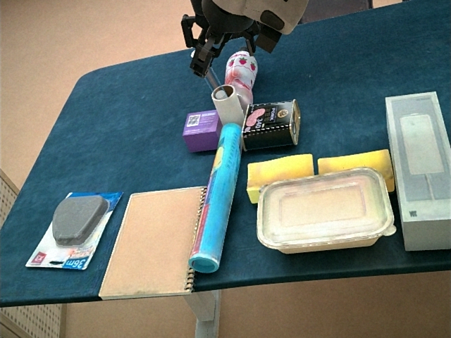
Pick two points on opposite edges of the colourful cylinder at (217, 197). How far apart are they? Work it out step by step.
Real size ≈ 4.4 cm
Endpoints: (205, 194), (231, 201)
Size in pixels = √((231 − 205)² + (201 − 194)²) = 27 px
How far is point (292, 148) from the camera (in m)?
0.84
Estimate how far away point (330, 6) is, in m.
1.25
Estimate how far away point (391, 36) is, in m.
1.00
